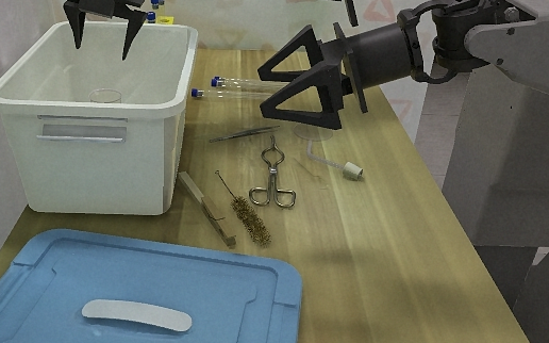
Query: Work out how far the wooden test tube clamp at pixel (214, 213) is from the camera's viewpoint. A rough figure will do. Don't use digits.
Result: Seventy-two centimetres.
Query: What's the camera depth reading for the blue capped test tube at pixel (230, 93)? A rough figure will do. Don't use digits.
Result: One hundred six centimetres.
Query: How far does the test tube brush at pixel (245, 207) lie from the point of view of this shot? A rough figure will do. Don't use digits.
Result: Seventy-five centimetres.
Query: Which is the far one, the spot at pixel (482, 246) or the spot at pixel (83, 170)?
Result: The spot at pixel (482, 246).
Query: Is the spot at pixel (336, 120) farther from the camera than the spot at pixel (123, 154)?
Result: No.
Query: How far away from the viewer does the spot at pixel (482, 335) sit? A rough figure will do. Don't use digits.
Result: Sixty centimetres.
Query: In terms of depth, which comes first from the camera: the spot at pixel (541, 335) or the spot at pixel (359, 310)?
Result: The spot at pixel (359, 310).
